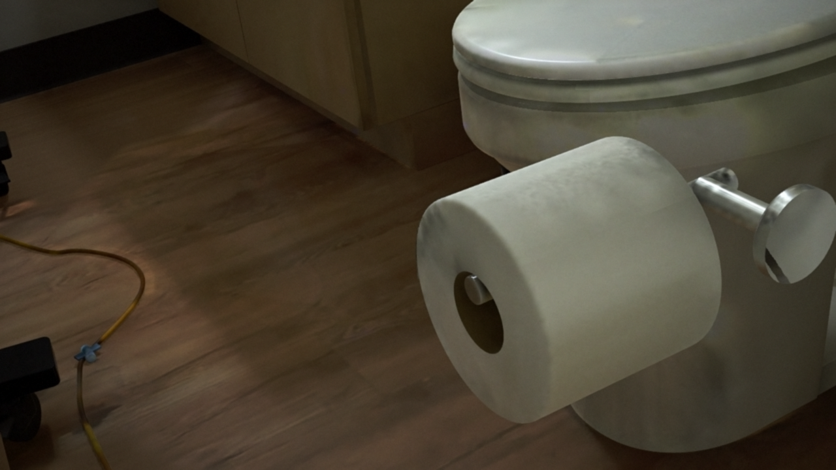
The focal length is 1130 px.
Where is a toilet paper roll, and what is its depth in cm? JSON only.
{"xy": [623, 282], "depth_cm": 52.4}
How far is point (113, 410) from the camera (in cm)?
138.1
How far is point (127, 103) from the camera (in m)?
2.333
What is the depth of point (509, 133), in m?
0.993
